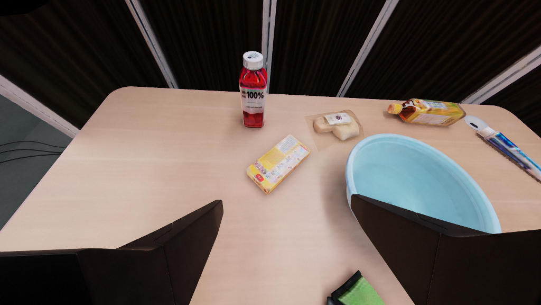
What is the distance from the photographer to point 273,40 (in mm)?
738

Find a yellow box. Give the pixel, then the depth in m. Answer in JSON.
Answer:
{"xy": [286, 149], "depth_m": 0.389}

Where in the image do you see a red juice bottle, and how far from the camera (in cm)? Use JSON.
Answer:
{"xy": [254, 88], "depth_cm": 33.7}

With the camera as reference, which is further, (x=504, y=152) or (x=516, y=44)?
(x=516, y=44)

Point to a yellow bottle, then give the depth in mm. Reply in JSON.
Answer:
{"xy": [448, 114], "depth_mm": 470}

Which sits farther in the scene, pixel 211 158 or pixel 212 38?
pixel 212 38

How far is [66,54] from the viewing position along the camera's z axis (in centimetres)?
44.7

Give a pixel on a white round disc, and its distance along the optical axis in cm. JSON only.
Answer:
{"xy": [473, 122], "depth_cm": 53.9}

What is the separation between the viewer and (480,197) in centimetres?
28.9

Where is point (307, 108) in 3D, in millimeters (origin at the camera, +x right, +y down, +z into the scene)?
(122, -144, 514)

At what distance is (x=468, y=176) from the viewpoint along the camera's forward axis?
0.308 m

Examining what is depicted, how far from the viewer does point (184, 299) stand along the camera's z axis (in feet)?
0.212

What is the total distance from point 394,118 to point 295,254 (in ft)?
1.721

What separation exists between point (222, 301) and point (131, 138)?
0.419 meters

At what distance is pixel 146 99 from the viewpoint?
1.570ft

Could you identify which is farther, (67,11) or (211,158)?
(67,11)

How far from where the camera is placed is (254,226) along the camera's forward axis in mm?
318

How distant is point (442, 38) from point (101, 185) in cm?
130.7

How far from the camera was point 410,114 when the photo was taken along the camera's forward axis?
484mm

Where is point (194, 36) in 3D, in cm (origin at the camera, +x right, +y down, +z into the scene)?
(-33.6, -51.2, 69.8)

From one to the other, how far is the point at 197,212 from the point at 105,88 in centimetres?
77.2
